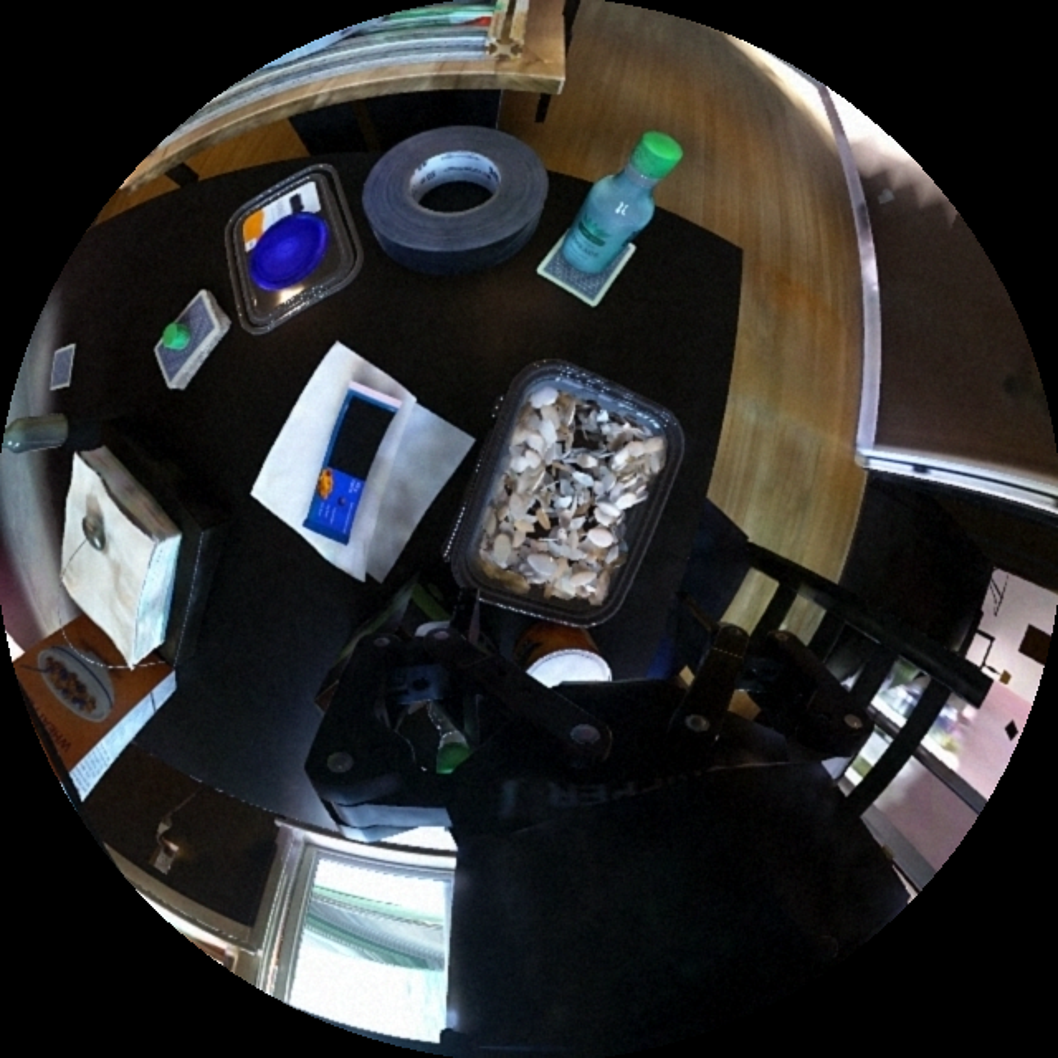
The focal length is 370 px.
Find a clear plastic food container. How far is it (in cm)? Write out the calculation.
Location: (577, 445)
Opposite edges: (519, 613), (607, 378)
Span in pixels = √((607 − 519)² + (613 − 378)²) = 251 px
Actual span ≈ 18.8 cm
Distance = focal length × actual span ÷ span in pixels = 370 × 18.8 ÷ 251 = 27.7 cm
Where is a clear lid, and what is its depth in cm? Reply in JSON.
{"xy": [338, 247], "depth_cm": 23.8}
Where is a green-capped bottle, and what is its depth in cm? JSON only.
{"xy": [600, 238], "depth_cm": 20.9}
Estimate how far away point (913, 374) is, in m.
0.880
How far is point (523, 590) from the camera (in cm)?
29.2
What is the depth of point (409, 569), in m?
0.326
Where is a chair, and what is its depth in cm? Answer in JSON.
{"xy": [726, 551], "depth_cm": 69.8}
